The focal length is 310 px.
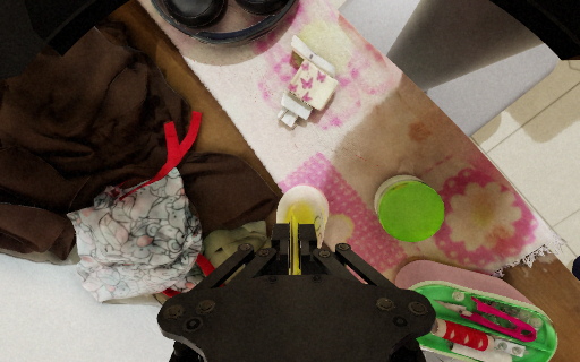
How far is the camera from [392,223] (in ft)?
1.073

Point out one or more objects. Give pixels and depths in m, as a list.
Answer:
- red thread spool (482, 338): 0.300 m
- green sewing box tray (546, 337): 0.304 m
- patterned cloth (160, 229): 0.363 m
- pink thread snips (480, 320): 0.307 m
- jar (421, 206): 0.320 m

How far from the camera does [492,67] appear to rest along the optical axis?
75.4cm

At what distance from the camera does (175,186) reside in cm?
37.1

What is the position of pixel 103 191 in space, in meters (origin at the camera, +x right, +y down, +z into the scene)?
(-0.231, 0.013, 0.384)

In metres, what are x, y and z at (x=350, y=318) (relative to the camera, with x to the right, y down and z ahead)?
(0.019, 0.043, 0.097)

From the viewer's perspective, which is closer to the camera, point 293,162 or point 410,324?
point 410,324

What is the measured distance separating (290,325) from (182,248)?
31.2 cm

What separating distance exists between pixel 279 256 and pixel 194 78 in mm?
319

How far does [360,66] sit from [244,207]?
0.211 metres

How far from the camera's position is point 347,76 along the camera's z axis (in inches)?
13.88

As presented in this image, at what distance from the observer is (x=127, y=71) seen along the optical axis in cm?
34.1

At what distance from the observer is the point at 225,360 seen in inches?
3.33

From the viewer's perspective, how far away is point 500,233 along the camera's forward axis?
355 millimetres

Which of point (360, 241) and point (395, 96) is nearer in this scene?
point (395, 96)

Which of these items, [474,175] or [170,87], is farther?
[170,87]

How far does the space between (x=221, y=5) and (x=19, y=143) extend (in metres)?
0.264

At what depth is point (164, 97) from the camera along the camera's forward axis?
0.369 meters
